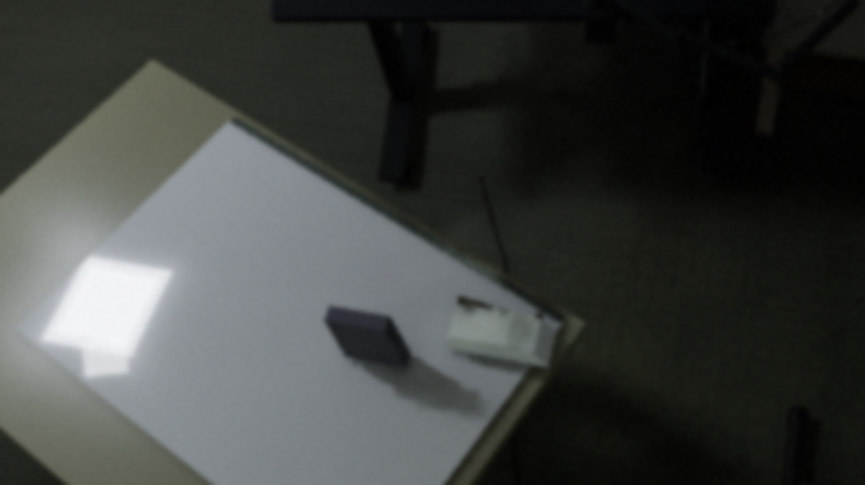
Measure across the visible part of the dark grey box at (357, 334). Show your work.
Actual span ≈ 14.0 cm
Edge pixels: (330, 329), (407, 344)
Span in pixels = sqrt((407 - 330)^2 + (344 - 329)^2) = 78 px
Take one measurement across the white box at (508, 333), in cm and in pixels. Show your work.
Actual span ≈ 19.3 cm
Edge pixels: (452, 321), (554, 344)
Span in pixels = sqrt((554 - 452)^2 + (344 - 321)^2) = 105 px
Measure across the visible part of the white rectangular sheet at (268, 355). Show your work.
Actual span ≈ 59.5 cm
Edge pixels: (188, 462), (381, 205)
Span in pixels = sqrt((381 - 188)^2 + (462 - 205)^2) = 321 px
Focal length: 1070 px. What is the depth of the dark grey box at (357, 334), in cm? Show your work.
Depth = focal length * actual span / span in pixels = 1070 * 14.0 / 78 = 192.1 cm
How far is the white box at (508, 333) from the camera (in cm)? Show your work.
Depth = focal length * actual span / span in pixels = 1070 * 19.3 / 105 = 196.7 cm
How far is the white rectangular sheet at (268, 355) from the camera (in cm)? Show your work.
Depth = focal length * actual span / span in pixels = 1070 * 59.5 / 321 = 198.3 cm
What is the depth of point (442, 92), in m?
3.333
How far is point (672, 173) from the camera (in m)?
3.127
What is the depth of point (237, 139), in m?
2.323
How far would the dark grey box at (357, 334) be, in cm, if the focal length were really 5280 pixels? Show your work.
Depth = focal length * actual span / span in pixels = 5280 * 14.0 / 78 = 947.7 cm
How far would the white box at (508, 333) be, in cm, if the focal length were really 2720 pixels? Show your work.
Depth = focal length * actual span / span in pixels = 2720 * 19.3 / 105 = 500.0 cm
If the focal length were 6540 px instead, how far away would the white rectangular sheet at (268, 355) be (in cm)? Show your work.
Depth = focal length * actual span / span in pixels = 6540 * 59.5 / 321 = 1212.2 cm
